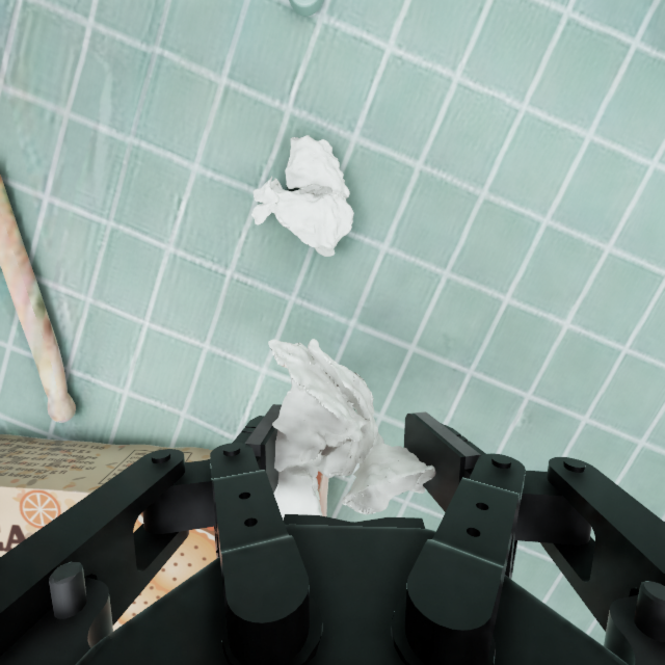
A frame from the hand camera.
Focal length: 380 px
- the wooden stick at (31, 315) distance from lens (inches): 9
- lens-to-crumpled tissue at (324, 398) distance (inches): 5
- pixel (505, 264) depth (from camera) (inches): 9
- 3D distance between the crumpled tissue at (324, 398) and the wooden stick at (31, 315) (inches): 8
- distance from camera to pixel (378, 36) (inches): 8
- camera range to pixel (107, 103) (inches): 8
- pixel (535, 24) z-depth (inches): 8
